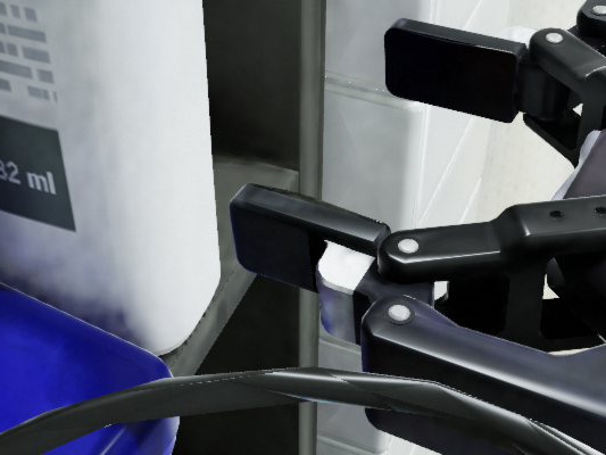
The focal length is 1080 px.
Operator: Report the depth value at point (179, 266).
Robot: about 32.7cm
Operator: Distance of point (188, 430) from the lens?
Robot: about 56.7cm
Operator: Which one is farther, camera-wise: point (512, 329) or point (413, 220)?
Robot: point (413, 220)
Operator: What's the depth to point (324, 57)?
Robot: about 41.0cm
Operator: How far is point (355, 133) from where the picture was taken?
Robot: about 42.8cm
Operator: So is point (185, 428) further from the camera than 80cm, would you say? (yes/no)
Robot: no
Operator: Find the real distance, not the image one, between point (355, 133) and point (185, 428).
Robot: about 21.5cm
